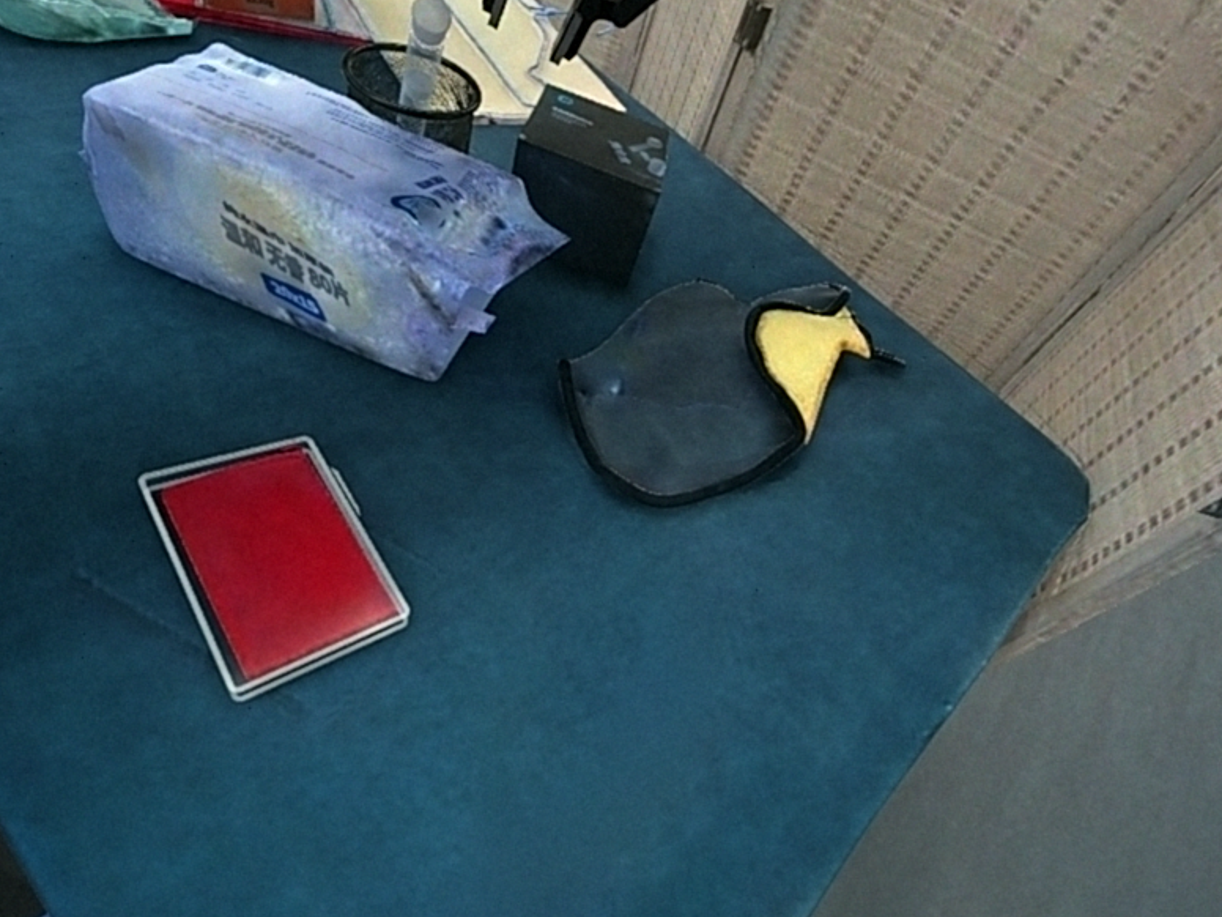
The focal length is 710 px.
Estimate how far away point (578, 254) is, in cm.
56.5
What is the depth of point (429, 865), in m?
0.300
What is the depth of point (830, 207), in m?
0.850
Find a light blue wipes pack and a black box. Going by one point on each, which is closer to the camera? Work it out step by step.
Light blue wipes pack: at (314, 193), depth: about 37.5 cm
Black box: at (614, 178), depth: about 51.9 cm
Compare the depths: 37.5 < 51.9
Answer: light blue wipes pack
